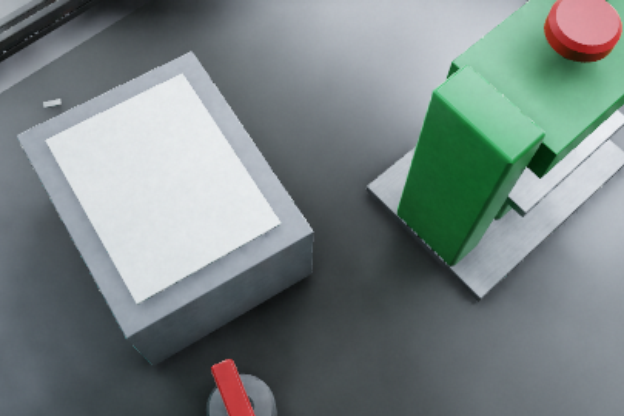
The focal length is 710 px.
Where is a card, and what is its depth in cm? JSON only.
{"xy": [133, 190], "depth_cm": 44.8}
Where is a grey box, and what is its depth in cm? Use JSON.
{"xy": [224, 291], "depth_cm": 44.3}
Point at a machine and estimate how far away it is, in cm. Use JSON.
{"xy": [527, 93], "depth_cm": 39.5}
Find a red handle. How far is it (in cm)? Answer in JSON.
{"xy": [236, 402], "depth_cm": 40.6}
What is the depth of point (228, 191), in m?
0.450
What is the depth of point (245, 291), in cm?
46.7
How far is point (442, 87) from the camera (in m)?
0.381
